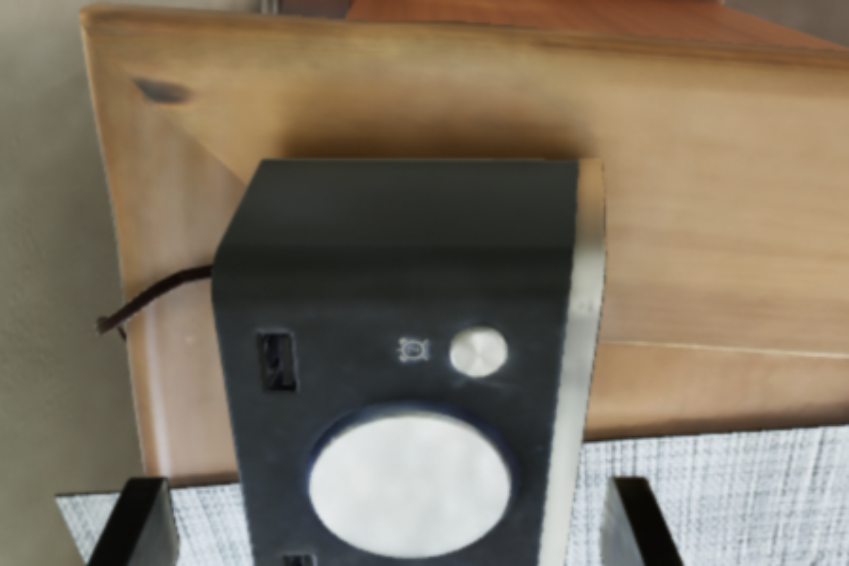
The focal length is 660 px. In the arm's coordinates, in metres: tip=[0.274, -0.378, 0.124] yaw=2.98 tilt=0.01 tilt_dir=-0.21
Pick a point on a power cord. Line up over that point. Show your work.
Power cord: pixel (108, 323)
Where the gripper would land: (395, 323)
Offset right in the picture ≈ -0.083 m
Offset up in the picture ≈ 0.000 m
Picture right, in the arm's axes = (cos(yaw), sin(yaw)) = (cos(2.98), sin(2.98)) = (-0.987, 0.161)
Picture up, in the arm's axes = (-sin(yaw), cos(yaw)) = (-0.161, -0.987)
Move = offset right * picture right + offset up * picture up = -0.083 * (-0.987, 0.161) + 0.000 * (-0.161, -0.987) = (0.082, -0.013) m
Target = tip + move = (0.274, -0.378) + (0.082, -0.013) = (0.356, -0.391) m
Distance to move = sqrt(0.082^2 + (-0.013)^2) = 0.083 m
Lined up already (within 0.02 m)? 0.083 >= 0.02, so no
